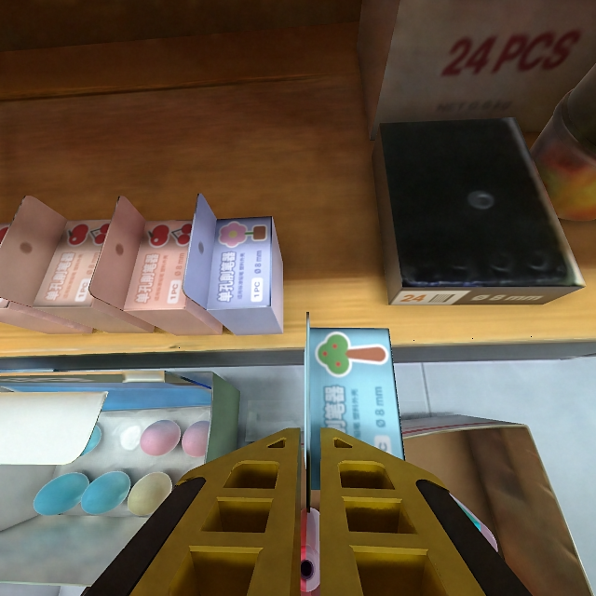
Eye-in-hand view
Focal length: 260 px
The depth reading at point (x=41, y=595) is 21.7 cm.
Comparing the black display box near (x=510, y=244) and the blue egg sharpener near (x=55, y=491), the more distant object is the blue egg sharpener.
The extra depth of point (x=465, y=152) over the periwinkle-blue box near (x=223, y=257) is 5.1 cm.
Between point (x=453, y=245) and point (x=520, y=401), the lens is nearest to point (x=453, y=245).
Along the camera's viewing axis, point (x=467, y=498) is 23.9 cm out.
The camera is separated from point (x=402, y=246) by 16.7 cm.
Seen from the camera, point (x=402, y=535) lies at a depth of 4.1 cm.
